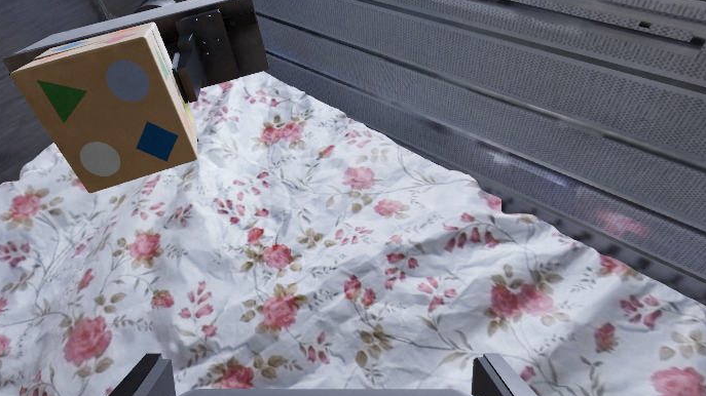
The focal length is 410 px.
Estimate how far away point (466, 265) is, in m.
0.664
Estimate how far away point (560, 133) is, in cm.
134.6
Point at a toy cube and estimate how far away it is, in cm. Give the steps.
Location: (109, 106)
Opposite edges: (79, 41), (135, 179)
Apparent size = √((135 − 79)² + (179 − 41)²) = 149 px
Actual size ≈ 5.9 cm
Depth = focal length × actual size / apparent size = 410 × 5.9 / 149 = 16.2 cm
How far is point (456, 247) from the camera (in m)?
0.678
